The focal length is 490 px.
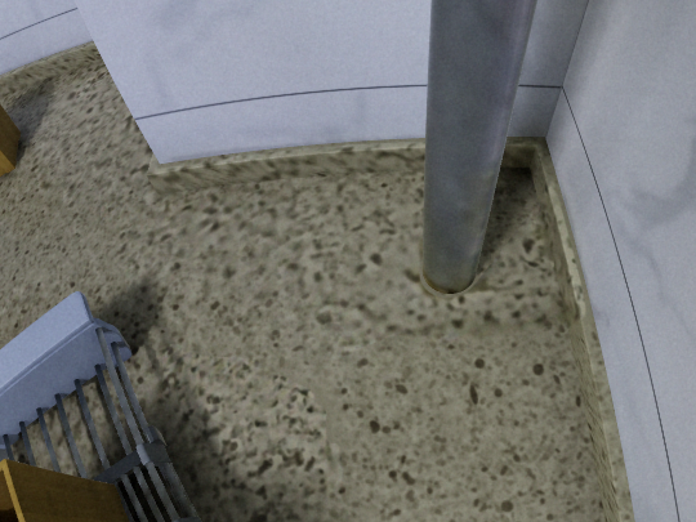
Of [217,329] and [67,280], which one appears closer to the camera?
[217,329]

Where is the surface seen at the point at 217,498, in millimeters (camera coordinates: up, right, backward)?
(-195, -120, -379)

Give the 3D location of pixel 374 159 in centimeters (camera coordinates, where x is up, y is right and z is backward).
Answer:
(10.5, 2.5, -50.6)

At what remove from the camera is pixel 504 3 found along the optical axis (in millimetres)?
188

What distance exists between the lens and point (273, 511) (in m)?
0.37

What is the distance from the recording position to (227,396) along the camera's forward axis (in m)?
0.42

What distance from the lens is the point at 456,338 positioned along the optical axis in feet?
1.38

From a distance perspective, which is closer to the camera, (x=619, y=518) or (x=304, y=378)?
(x=619, y=518)

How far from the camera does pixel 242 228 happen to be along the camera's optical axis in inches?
20.01

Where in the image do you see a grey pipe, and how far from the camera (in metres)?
(464, 111), 0.250 metres

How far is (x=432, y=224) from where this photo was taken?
361 millimetres

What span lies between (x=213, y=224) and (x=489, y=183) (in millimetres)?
313

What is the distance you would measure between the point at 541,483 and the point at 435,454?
0.09 m

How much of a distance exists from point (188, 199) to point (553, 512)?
482 mm

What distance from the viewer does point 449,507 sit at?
1.151 feet

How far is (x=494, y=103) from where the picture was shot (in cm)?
24.3

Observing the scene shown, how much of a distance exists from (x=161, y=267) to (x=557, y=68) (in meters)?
0.43

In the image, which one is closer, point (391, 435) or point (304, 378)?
point (391, 435)
